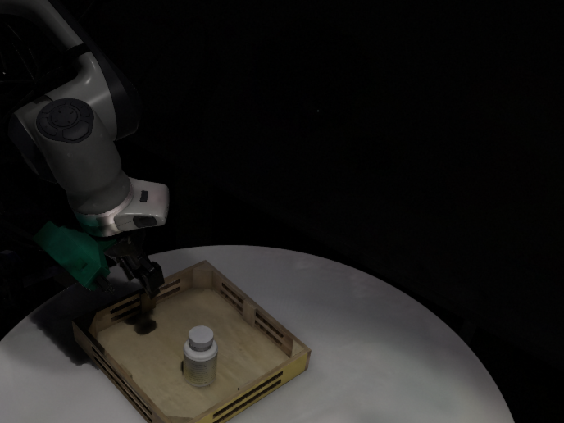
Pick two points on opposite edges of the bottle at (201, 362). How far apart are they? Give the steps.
Actual span ≈ 5.4 cm
Opposite edges: (183, 362), (217, 363)
Span in the image = √((217 - 183)² + (363 - 362)²) = 34 px
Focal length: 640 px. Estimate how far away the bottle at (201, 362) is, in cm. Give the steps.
Distance = focal length × actual span / span in the image = 640 × 5.4 / 34 = 101.6 cm
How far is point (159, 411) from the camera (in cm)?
95.7
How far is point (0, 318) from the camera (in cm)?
256.3
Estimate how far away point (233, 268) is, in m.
1.304
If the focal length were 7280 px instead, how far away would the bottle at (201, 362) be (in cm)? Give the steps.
Distance = focal length × actual span / span in the image = 7280 × 5.4 / 34 = 1156.2 cm
